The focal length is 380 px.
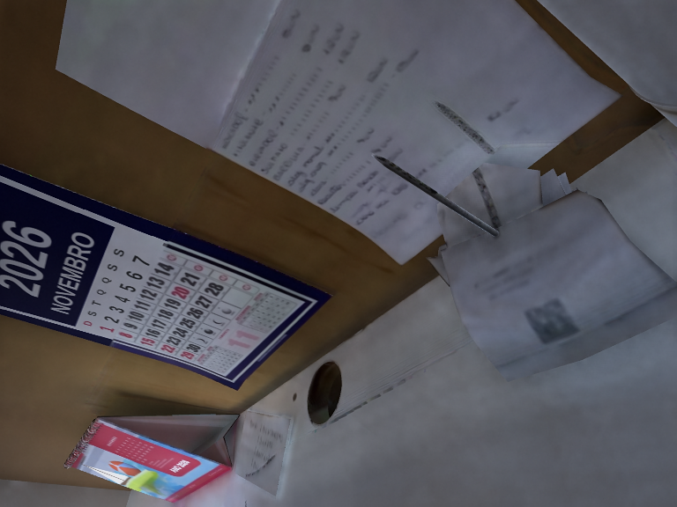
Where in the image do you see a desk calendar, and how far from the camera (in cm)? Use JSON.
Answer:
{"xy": [186, 458], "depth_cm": 45.4}

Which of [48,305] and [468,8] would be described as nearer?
[468,8]

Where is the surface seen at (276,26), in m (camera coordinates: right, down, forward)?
(-0.026, -0.094, 0.157)

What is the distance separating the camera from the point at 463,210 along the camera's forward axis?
16.6 centimetres

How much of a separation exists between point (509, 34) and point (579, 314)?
120mm

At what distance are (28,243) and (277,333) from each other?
187 mm

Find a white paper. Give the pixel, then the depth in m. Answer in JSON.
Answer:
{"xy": [556, 264], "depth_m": 0.152}

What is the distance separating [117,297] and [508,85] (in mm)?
300

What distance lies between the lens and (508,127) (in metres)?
0.192

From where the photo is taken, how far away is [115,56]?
16.7 centimetres

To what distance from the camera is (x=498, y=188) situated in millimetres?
180

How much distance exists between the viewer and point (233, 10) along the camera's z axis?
0.502ft

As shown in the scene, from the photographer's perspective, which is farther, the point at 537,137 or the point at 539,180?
the point at 537,137

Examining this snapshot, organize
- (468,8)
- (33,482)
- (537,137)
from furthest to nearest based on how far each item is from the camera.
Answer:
1. (33,482)
2. (537,137)
3. (468,8)

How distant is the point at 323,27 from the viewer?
15.8 cm

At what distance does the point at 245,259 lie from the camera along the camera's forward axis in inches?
10.66

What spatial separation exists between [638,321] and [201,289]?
0.259 metres

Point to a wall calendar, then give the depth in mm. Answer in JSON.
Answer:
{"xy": [64, 260], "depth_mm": 263}

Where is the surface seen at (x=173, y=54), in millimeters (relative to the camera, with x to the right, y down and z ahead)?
(-72, -87, 166)

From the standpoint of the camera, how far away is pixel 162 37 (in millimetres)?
161
